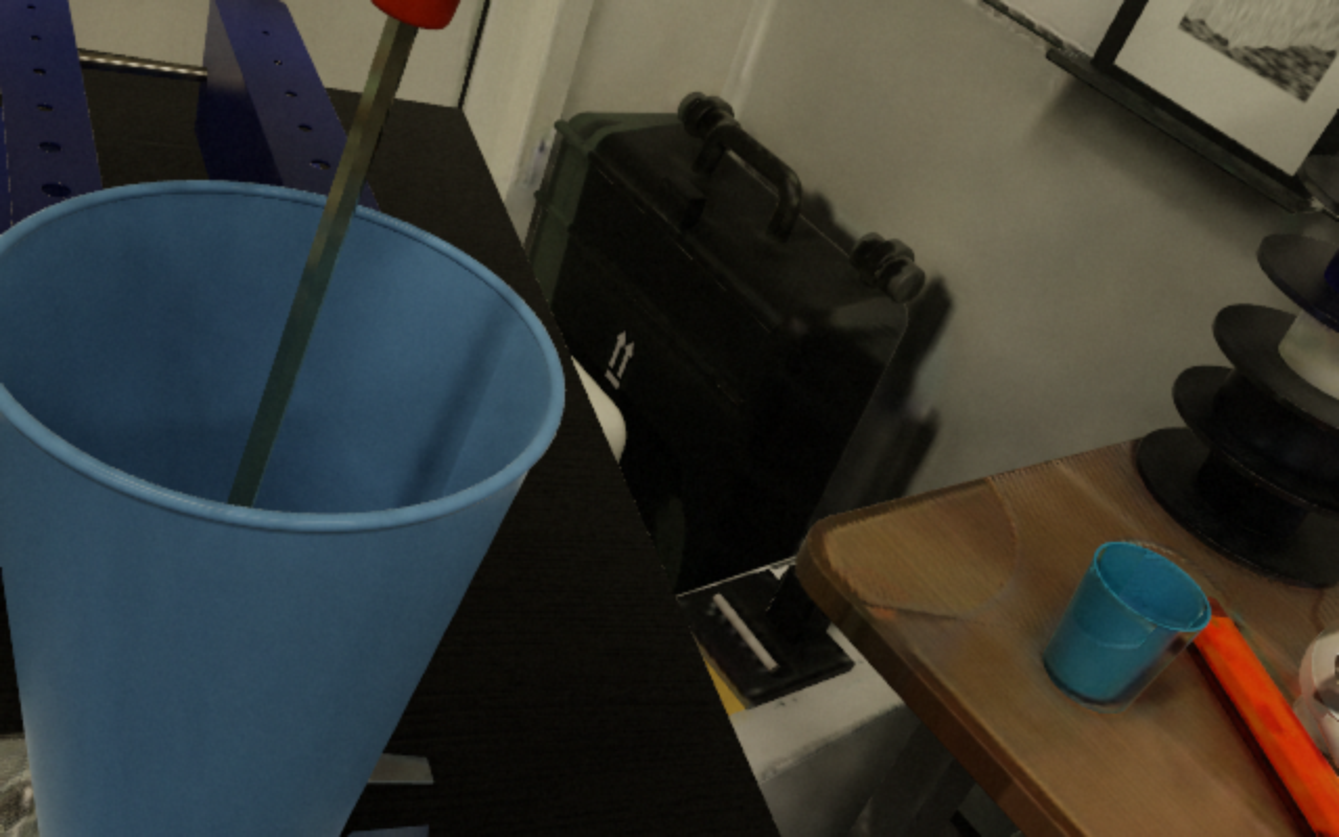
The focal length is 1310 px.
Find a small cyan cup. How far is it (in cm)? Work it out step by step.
Pixel: (1086, 660)
Edge pixels: (1086, 709), (1167, 558)
Size in pixels = √((1167 − 1086)² + (709 − 558)²) = 171 px
True size ≈ 11.1 cm
Depth = focal length × true size / size in pixels = 1310 × 11.1 / 171 = 85.0 cm
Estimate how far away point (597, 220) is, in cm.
160.8
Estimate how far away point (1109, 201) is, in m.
1.39
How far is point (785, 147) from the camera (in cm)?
174.0
